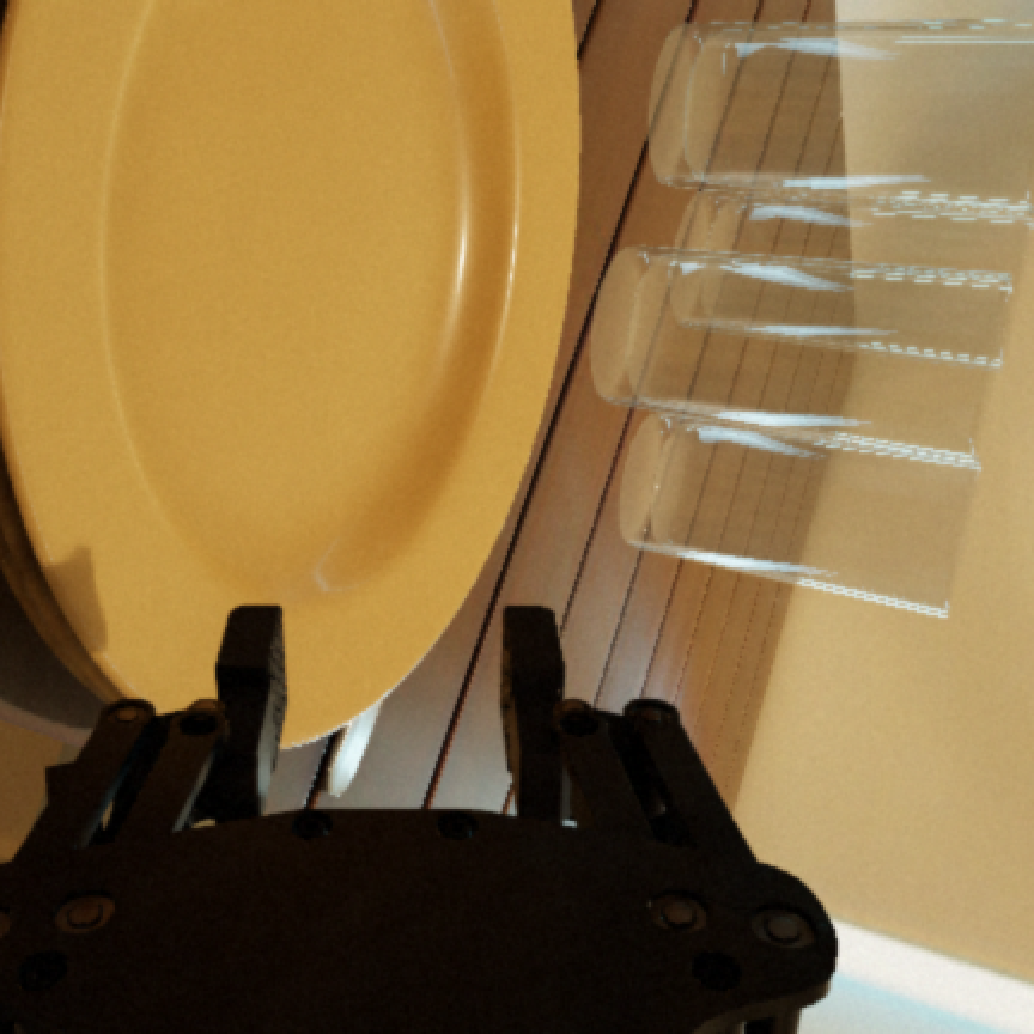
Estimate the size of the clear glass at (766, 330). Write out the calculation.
Actual size ≈ 15.0 cm
Endpoints: (596, 301), (995, 371)
Size in pixels = √((995 - 596)² + (371 - 301)²) = 405 px
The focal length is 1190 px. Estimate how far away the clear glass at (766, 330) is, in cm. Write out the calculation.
Depth = focal length · actual size / size in pixels = 1190 · 15.0 / 405 = 44.1 cm
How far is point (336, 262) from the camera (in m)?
0.280
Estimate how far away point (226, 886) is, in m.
0.123
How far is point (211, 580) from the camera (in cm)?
24.2
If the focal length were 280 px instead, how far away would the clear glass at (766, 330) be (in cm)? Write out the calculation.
Depth = focal length · actual size / size in pixels = 280 · 15.0 / 405 = 10.4 cm
